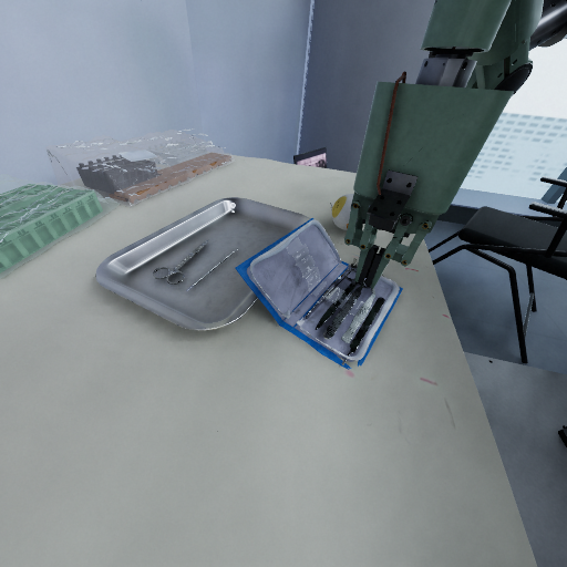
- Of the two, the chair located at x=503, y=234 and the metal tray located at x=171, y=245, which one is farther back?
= chair
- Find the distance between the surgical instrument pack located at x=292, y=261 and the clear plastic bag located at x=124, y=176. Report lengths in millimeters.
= 431
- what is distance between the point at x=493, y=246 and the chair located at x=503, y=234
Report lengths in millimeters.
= 119
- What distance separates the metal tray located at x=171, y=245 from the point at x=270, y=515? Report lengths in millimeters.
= 351
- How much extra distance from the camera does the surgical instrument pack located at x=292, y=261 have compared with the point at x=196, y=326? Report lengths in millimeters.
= 65
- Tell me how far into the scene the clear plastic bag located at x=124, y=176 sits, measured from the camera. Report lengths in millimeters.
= 490
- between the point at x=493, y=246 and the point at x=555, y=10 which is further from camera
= point at x=493, y=246
